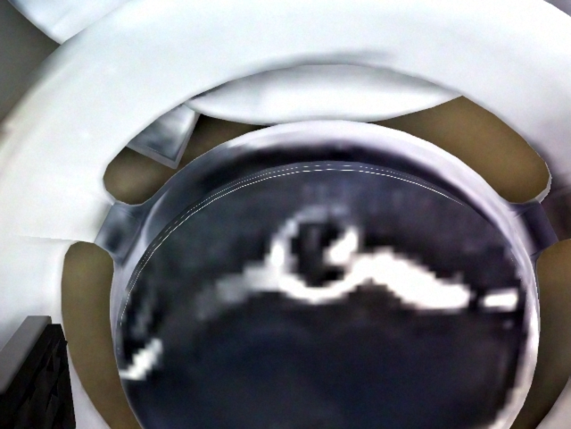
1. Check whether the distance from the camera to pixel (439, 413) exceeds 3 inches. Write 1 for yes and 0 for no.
1
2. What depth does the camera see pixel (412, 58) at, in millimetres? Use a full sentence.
From the lens, pixel (412, 58) is about 107 millimetres away.
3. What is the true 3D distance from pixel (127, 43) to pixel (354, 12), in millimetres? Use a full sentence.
Pixel (127, 43) and pixel (354, 12) sit about 34 millimetres from each other.
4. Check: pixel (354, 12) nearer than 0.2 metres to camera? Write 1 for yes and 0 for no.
1
